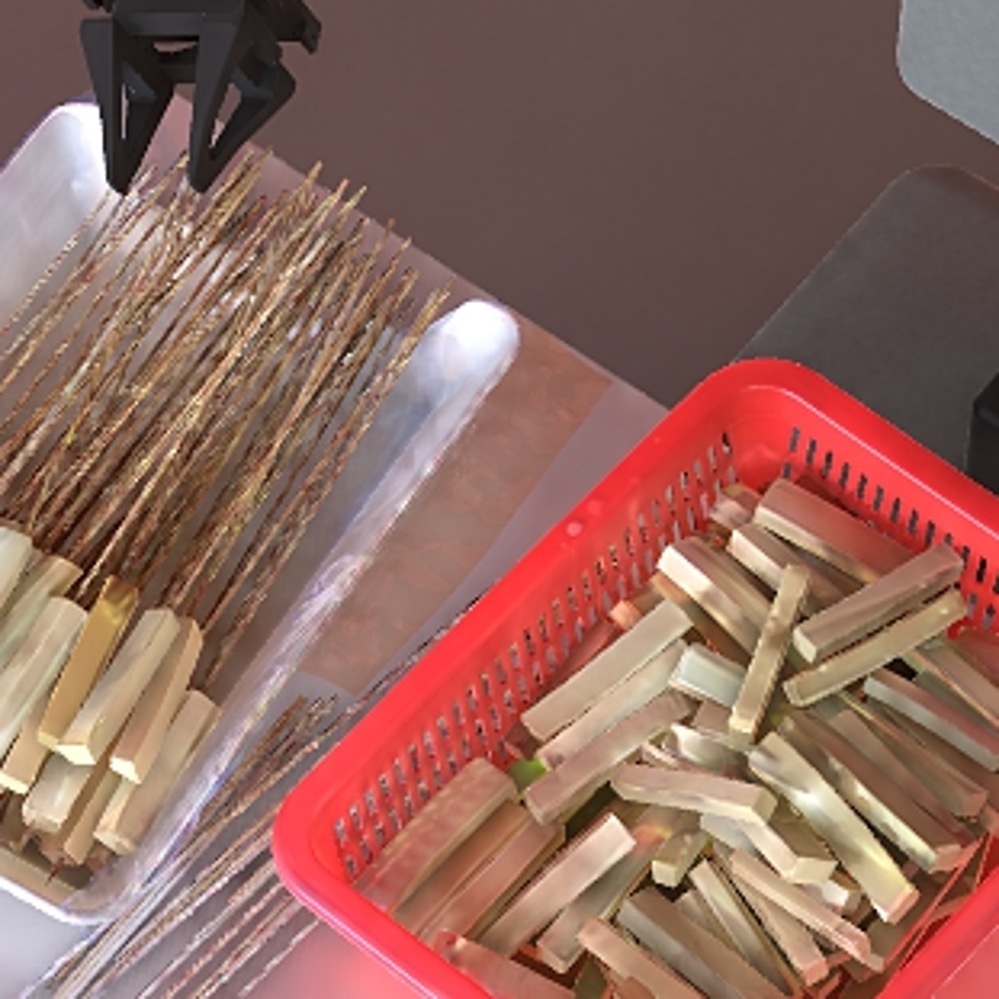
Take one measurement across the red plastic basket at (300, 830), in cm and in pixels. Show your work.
Physical size ≈ 27.7 cm
Opposite edges: (520, 562), (961, 966)
Apparent size = √((961 - 520)² + (966 - 562)²) = 598 px
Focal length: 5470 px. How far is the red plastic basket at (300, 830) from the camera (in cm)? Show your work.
Depth = focal length × physical size / apparent size = 5470 × 27.7 / 598 = 253.4 cm
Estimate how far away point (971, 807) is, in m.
2.422
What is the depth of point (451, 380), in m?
2.630
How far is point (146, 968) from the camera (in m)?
2.492
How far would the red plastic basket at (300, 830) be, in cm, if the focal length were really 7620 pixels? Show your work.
Depth = focal length × physical size / apparent size = 7620 × 27.7 / 598 = 353.0 cm
